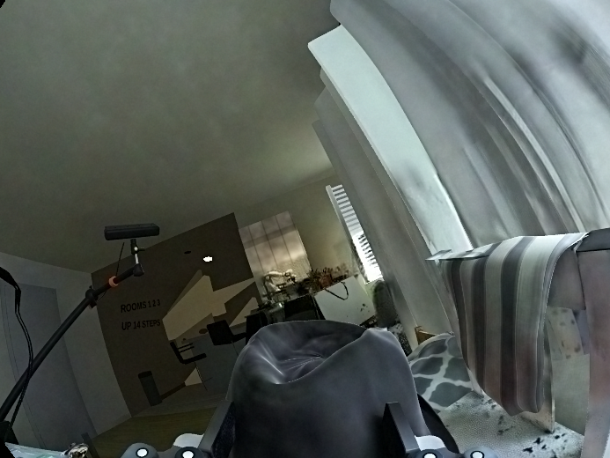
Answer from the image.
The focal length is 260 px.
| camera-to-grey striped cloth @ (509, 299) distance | 151 millimeters |
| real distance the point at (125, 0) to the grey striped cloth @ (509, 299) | 1605 millimeters |
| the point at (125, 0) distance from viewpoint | 692 millimeters |
